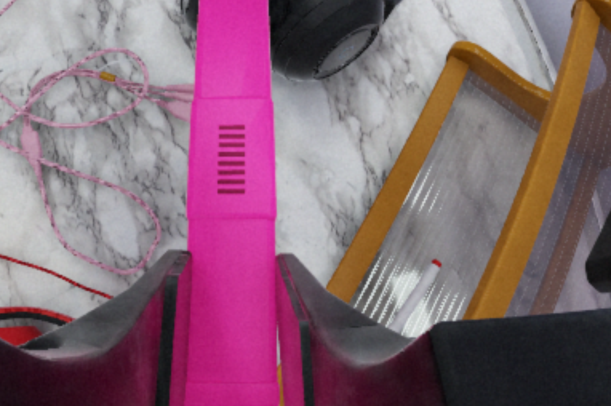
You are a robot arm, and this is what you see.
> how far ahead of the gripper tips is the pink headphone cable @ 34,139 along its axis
20.0 cm.
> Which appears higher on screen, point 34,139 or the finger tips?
Point 34,139.
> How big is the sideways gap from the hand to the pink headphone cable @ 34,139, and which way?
16.0 cm to the left.
